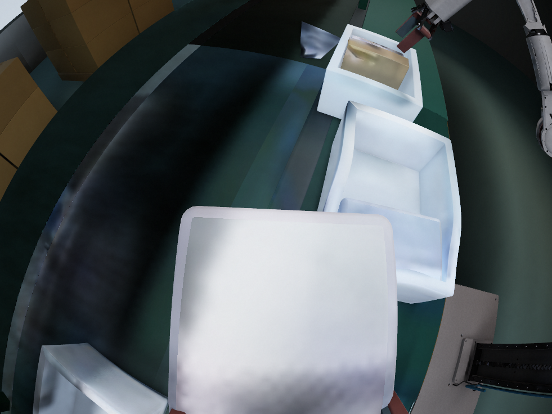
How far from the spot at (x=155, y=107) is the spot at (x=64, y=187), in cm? Best guess: 28.0 cm.
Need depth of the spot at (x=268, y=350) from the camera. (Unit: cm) Looks like 7.0 cm.
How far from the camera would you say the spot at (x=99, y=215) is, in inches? I'd say 14.5 in.
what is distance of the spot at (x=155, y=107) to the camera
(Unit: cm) It's 47.8 cm away.
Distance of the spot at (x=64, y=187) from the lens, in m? It's 0.389 m away.
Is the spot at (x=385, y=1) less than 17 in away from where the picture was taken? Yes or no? no
